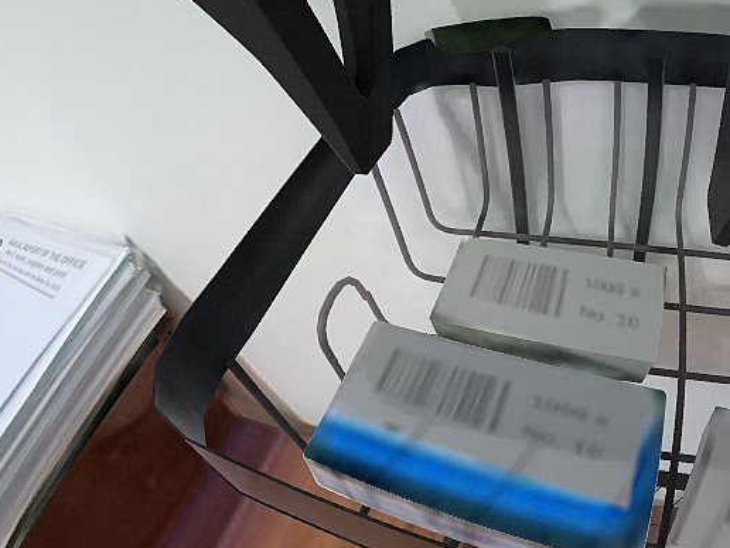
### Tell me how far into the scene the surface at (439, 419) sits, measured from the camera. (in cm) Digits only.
9.5

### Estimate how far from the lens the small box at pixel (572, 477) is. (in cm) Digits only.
7.9

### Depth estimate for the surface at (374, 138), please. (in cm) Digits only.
9.6

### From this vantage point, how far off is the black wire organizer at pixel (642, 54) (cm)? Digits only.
10.6

